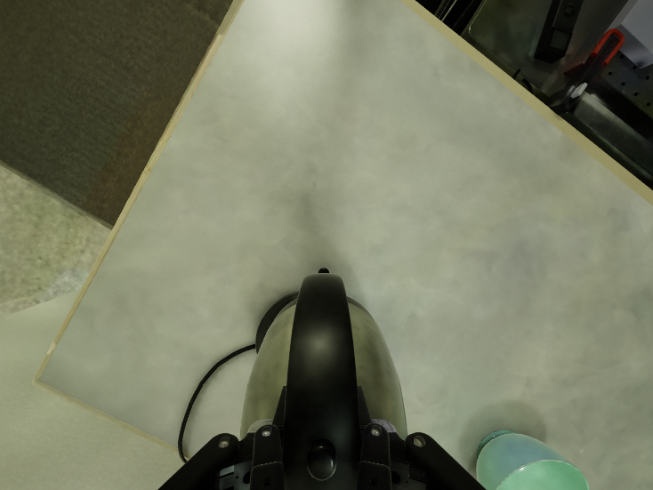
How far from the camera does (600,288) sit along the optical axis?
1.228ft

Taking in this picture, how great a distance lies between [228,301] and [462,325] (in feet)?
1.206

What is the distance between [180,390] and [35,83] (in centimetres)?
145.2

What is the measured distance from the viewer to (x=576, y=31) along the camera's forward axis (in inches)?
13.19

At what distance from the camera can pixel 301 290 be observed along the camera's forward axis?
15.3 centimetres

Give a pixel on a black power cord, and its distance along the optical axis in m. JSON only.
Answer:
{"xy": [230, 355], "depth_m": 0.354}

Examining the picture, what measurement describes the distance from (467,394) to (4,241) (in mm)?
1835

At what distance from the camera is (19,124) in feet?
3.157

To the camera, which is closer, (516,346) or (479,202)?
(479,202)

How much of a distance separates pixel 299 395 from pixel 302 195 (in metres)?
0.261

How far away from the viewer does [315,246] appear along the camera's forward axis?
1.120ft

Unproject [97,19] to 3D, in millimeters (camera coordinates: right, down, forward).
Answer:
(-930, -917, 916)

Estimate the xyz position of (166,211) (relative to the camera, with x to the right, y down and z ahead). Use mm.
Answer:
(-226, -48, 323)

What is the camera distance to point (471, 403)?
39.6 cm

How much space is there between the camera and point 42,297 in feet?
3.550

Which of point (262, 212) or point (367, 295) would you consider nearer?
point (262, 212)

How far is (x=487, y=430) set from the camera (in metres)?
0.406

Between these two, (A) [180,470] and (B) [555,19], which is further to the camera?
(B) [555,19]
